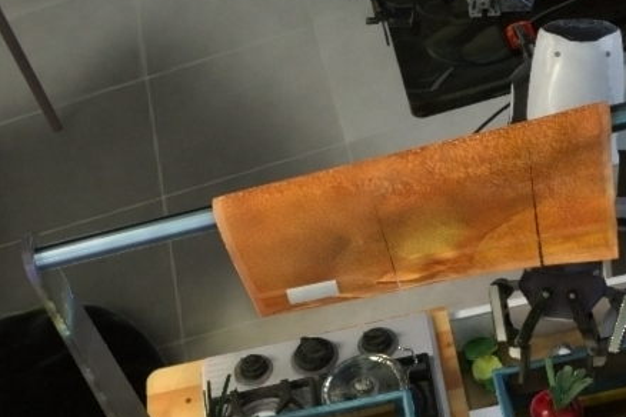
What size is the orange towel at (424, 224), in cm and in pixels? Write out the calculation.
Actual size ≈ 32.6 cm
Opposite edges: (238, 271), (612, 178)
Size in the image = √((612 - 238)² + (271 - 178)²) = 385 px
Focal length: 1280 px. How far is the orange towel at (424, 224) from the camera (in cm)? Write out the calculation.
Distance = focal length × actual size / size in the image = 1280 × 32.6 / 385 = 108.4 cm
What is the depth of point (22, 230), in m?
2.777
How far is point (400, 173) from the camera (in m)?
1.058
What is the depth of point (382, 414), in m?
1.347
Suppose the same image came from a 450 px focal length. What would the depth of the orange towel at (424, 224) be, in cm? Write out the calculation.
Distance = focal length × actual size / size in the image = 450 × 32.6 / 385 = 38.1 cm
